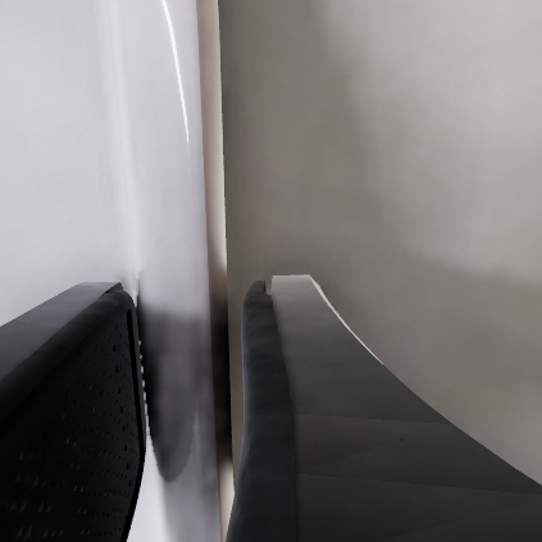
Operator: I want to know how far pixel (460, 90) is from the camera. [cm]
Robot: 7.4 centimetres
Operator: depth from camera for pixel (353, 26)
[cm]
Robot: 7.6 centimetres
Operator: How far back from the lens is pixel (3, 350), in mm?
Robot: 50 millimetres
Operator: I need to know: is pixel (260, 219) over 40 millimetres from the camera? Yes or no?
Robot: yes
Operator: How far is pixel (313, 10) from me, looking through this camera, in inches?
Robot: 3.0 inches
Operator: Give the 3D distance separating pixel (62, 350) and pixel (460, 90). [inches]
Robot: 2.0 inches
